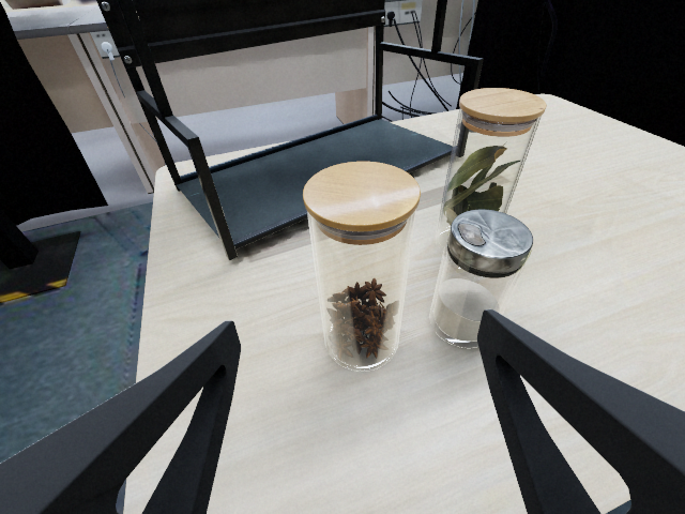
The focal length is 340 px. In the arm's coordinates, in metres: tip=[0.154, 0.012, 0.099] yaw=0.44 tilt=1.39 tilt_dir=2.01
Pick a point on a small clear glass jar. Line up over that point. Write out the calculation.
Small clear glass jar: pixel (458, 307)
Spot straight below the gripper: (359, 469)
Error right in the image ≈ 0.080 m
Error up in the image ≈ 0.095 m
Image right, in the arm's axes = (cos(yaw), sin(yaw)) = (cos(0.44), sin(0.44)) = (0.905, 0.426)
Image up, in the arm's axes = (-sin(yaw), cos(yaw)) = (-0.426, 0.905)
Move = error right × image right + error up × image up = 0.080 × (0.905, 0.426) + 0.095 × (-0.426, 0.905) = (0.032, 0.120) m
Target = tip + move = (0.154, 0.012) + (0.032, 0.120) = (0.186, 0.132) m
Distance to move = √(0.032² + 0.120²) = 0.124 m
Lined up already (within 0.02 m)? 0.124 ≥ 0.02, so no
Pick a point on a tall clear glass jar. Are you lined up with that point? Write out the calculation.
Tall clear glass jar: pixel (363, 277)
Spot straight below the gripper: (359, 469)
Error right in the image ≈ 0.005 m
Error up in the image ≈ 0.069 m
Image right, in the arm's axes = (cos(yaw), sin(yaw)) = (cos(0.44), sin(0.44)) = (0.905, 0.426)
Image up, in the arm's axes = (-sin(yaw), cos(yaw)) = (-0.426, 0.905)
Move = error right × image right + error up × image up = 0.005 × (0.905, 0.426) + 0.069 × (-0.426, 0.905) = (-0.025, 0.065) m
Target = tip + move = (0.154, 0.012) + (-0.025, 0.065) = (0.129, 0.077) m
Distance to move = √((-0.025)² + 0.065²) = 0.070 m
Lined up (within 0.02 m)? 0.070 ≥ 0.02, so no
